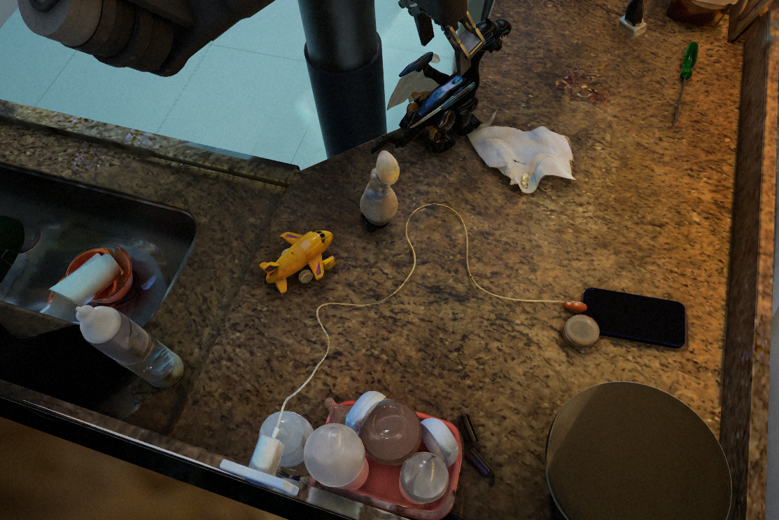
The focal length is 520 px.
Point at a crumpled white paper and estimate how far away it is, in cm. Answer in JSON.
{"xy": [500, 148], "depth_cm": 91.7}
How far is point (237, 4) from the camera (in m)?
0.52
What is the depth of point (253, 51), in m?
2.35
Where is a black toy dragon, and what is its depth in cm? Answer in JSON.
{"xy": [437, 95], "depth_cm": 89.0}
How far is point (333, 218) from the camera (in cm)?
91.9
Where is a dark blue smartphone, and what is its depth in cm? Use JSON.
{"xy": [658, 325], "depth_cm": 78.9}
